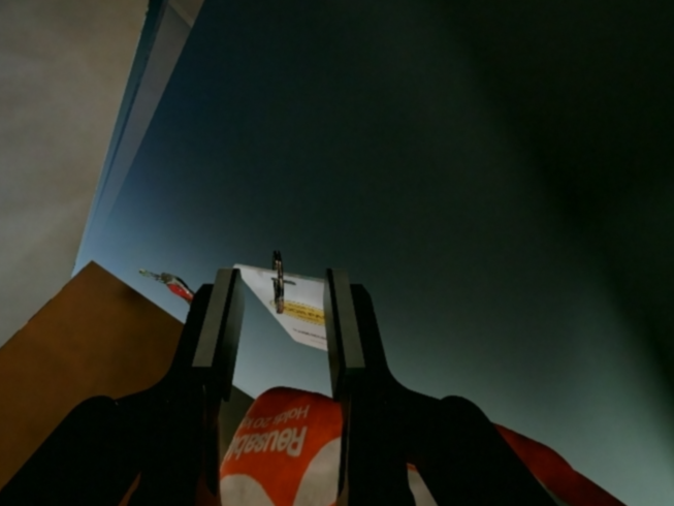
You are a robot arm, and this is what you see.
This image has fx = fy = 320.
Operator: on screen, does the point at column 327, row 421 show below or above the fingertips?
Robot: The point at column 327, row 421 appears below the fingertips in the image.
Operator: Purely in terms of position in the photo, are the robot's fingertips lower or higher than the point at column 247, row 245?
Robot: The robot's fingertips are lower in the photo.
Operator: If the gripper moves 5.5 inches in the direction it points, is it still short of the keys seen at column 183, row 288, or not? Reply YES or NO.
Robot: NO
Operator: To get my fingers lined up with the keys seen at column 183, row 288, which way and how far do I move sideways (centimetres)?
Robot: 7.0 centimetres to the left.
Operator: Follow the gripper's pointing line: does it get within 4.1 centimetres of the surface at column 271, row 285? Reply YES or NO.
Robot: YES
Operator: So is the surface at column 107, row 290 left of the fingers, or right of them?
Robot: It's left for the surface at column 107, row 290.
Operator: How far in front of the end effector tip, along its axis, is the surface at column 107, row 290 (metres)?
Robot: Approximately 0.116 metres.
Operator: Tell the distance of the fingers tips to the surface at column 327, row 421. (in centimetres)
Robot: About 16.3 centimetres from the surface at column 327, row 421.
